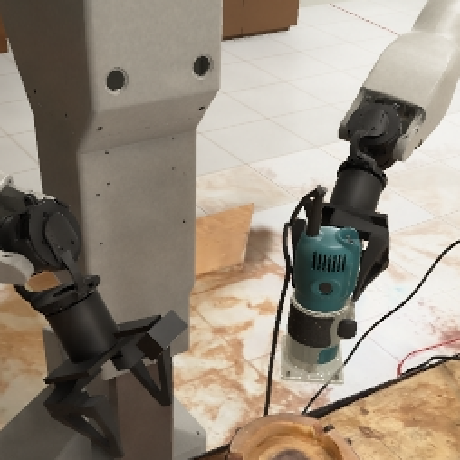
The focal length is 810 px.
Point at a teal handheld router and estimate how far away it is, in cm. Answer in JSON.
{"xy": [316, 308], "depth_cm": 93.3}
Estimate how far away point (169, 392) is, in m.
0.862
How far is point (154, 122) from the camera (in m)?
1.068
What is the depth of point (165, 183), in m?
1.165
